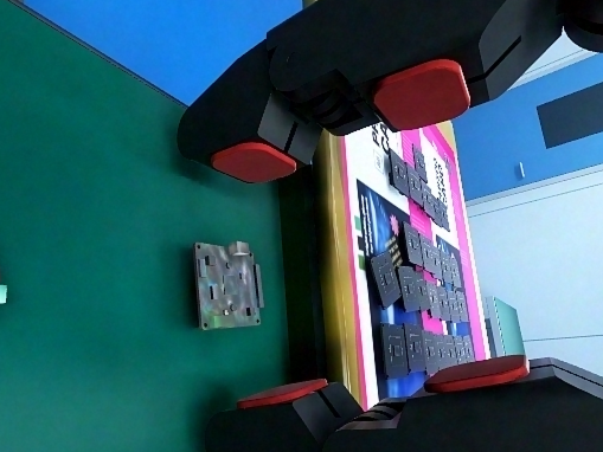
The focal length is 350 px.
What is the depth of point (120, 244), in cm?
14.1
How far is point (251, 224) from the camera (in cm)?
21.3
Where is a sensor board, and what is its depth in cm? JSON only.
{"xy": [390, 365], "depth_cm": 24.2}
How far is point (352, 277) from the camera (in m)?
0.23
